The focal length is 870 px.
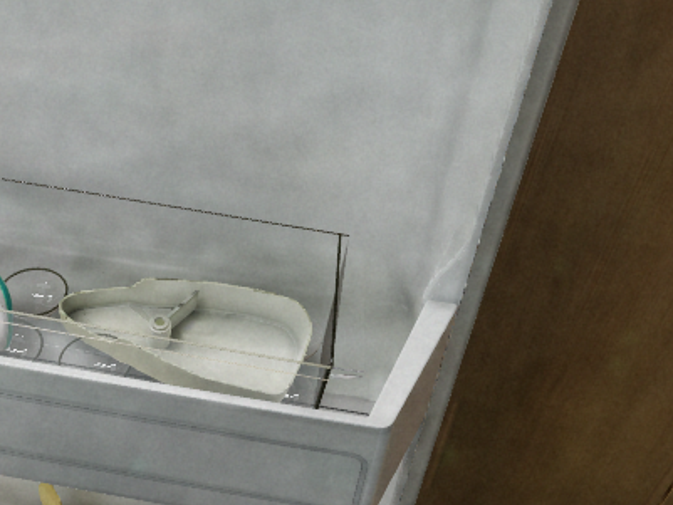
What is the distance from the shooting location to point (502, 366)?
844 mm

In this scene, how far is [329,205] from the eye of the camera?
1.745 feet

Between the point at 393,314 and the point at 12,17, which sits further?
the point at 393,314

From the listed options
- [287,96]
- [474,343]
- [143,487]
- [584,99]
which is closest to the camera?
[143,487]

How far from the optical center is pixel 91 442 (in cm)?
42.0

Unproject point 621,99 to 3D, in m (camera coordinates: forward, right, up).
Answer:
(0.644, 0.204, 0.110)

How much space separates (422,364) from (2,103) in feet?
0.953

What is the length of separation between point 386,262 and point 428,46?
0.151 meters

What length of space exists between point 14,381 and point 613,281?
0.527 m

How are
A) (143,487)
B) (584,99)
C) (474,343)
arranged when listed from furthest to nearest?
1. (474,343)
2. (584,99)
3. (143,487)

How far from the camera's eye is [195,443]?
413 mm

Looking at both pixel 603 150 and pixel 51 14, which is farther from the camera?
pixel 603 150

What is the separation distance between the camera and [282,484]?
1.401 ft

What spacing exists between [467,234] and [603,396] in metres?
0.486

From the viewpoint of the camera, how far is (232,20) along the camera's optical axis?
0.459m

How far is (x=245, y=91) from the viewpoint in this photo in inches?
19.13

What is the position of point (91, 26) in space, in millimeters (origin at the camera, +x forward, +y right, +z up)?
(467, -134, 124)

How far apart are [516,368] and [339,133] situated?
0.423 m

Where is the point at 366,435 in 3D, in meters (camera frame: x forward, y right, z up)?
(0.397, 0.013, -0.083)

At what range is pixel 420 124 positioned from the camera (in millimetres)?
490

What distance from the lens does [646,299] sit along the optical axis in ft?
2.510

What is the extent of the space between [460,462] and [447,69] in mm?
589

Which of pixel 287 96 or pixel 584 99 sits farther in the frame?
pixel 584 99
